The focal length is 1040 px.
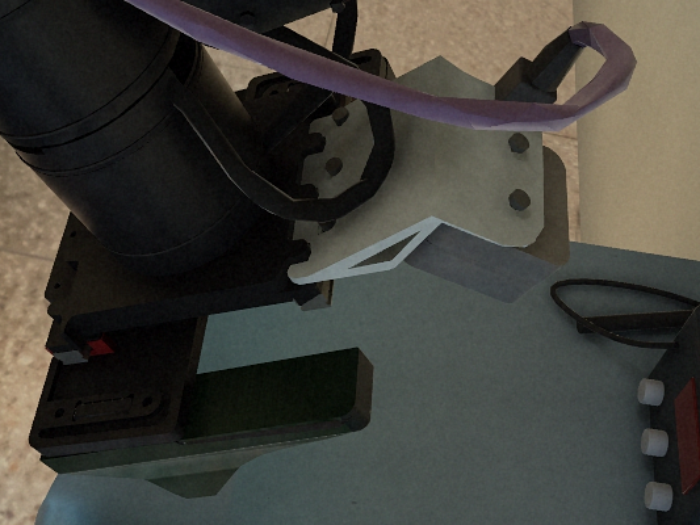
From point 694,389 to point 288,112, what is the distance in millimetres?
468

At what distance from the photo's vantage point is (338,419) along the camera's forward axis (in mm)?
274

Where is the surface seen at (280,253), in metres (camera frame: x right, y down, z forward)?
(-0.019, -0.002, 0.285)

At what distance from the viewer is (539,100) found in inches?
11.12

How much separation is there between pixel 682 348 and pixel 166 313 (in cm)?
50.4

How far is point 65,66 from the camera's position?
23.9 cm

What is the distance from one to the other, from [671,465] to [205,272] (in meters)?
0.50

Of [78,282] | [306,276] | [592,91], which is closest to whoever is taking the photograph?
[592,91]

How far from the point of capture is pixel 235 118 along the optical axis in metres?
0.28

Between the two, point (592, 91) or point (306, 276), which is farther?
point (306, 276)

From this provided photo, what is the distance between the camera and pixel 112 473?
325 mm

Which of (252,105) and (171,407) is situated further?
(252,105)

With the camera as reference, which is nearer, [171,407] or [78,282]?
[171,407]

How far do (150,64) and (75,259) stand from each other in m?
0.09

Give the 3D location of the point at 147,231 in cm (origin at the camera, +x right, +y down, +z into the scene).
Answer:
(-5.5, -0.8, 28.1)

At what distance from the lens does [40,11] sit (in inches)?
9.00

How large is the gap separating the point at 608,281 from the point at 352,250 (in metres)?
0.59

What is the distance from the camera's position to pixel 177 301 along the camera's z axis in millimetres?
292

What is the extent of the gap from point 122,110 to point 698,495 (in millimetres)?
512

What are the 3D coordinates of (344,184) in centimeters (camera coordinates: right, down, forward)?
(-0.1, -2.2, 28.9)

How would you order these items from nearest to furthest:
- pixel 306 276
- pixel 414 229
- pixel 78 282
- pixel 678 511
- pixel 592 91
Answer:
1. pixel 592 91
2. pixel 414 229
3. pixel 306 276
4. pixel 78 282
5. pixel 678 511

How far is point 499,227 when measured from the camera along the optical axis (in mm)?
264

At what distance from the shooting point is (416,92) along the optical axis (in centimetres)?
15.1
